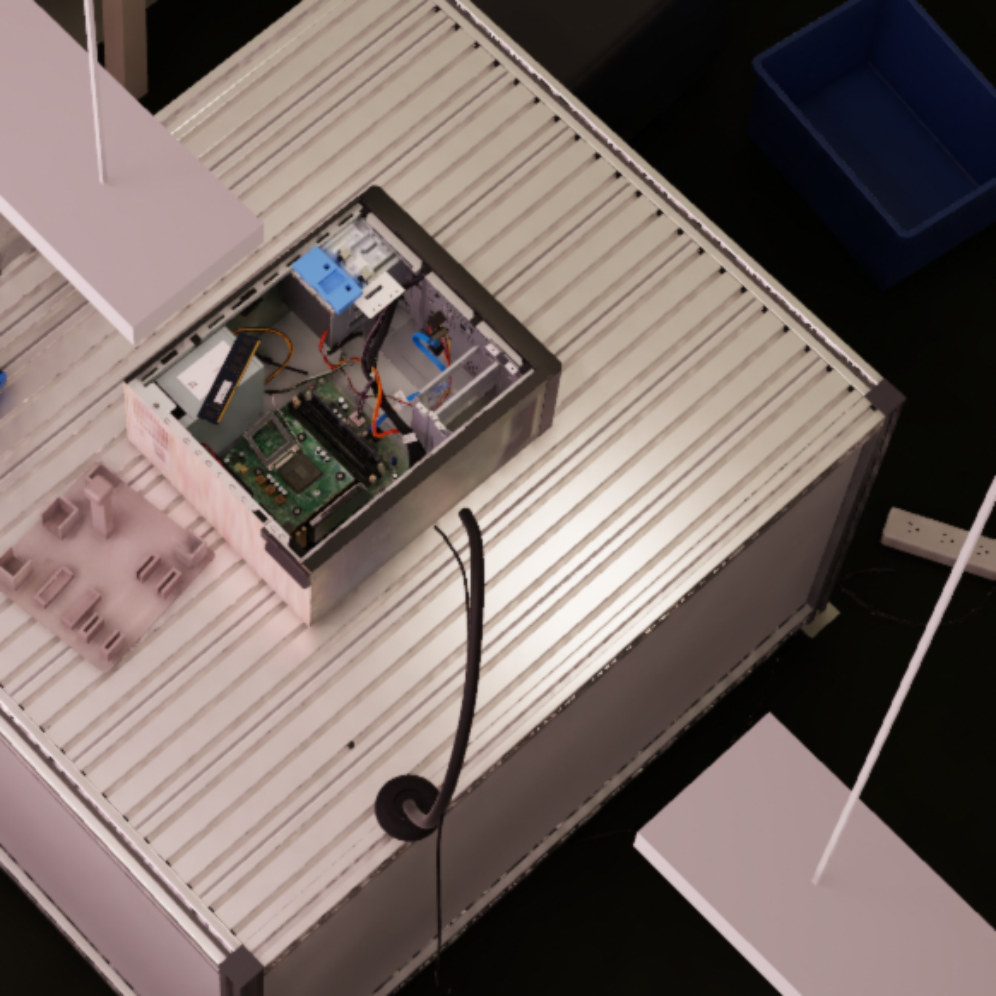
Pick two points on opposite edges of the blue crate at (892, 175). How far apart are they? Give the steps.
Actual span ≈ 43.4 cm
Opposite edges: (801, 29), (975, 233)
Span in the image = √((975 - 801)² + (233 - 29)²) = 268 px
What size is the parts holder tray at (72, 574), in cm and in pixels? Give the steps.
Actual span ≈ 21.5 cm
Opposite edges: (45, 626), (152, 505)
Span in the image = √((152 - 45)² + (626 - 505)²) = 162 px
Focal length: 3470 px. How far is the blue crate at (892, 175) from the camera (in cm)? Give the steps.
Depth = focal length × actual span / span in the image = 3470 × 43.4 / 268 = 561.9 cm
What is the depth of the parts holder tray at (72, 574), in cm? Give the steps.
Depth = focal length × actual span / span in the image = 3470 × 21.5 / 162 = 460.5 cm
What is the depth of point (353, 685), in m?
4.406
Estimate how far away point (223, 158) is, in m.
4.742
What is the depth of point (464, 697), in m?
3.943
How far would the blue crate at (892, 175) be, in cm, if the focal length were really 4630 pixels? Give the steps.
Depth = focal length × actual span / span in the image = 4630 × 43.4 / 268 = 749.8 cm
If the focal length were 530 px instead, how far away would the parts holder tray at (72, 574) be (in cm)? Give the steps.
Depth = focal length × actual span / span in the image = 530 × 21.5 / 162 = 70.3 cm
